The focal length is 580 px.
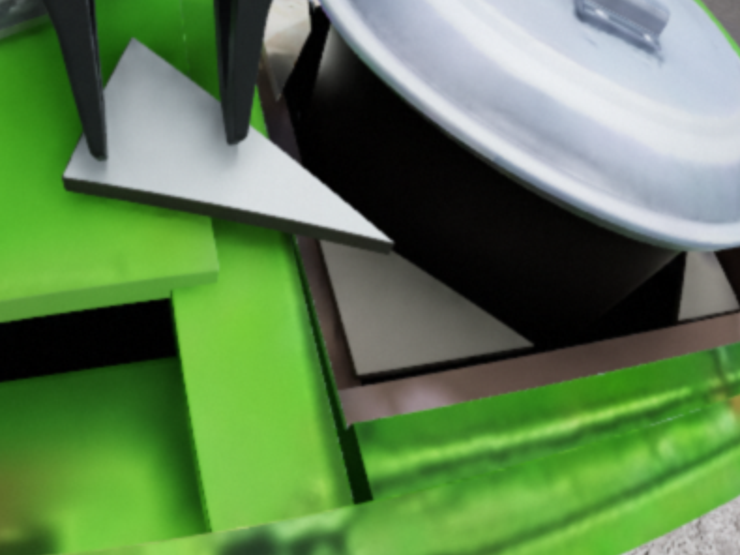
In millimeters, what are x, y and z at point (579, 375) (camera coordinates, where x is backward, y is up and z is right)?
(-242, -42, 94)

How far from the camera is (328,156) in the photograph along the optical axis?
0.956 ft

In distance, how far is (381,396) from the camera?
0.212 meters

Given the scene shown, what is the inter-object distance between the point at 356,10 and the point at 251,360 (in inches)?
5.40

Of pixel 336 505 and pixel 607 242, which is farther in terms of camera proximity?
pixel 607 242

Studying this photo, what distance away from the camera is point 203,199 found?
5.60 inches

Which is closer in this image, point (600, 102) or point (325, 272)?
point (600, 102)

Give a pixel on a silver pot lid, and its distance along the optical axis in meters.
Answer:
[639, 59], 0.205 meters

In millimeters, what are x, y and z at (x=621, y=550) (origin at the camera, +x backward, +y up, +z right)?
(-134, -72, 70)

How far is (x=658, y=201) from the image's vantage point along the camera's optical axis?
0.190 metres

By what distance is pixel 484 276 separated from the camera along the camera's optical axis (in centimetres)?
26.6

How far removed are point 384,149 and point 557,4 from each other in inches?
3.80

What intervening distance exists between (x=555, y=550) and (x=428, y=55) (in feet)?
0.525

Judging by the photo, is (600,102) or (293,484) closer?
(293,484)

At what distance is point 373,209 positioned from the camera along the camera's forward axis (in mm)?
275

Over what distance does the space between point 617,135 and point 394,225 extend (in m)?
0.116

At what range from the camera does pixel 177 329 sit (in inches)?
5.45

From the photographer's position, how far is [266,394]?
137 millimetres
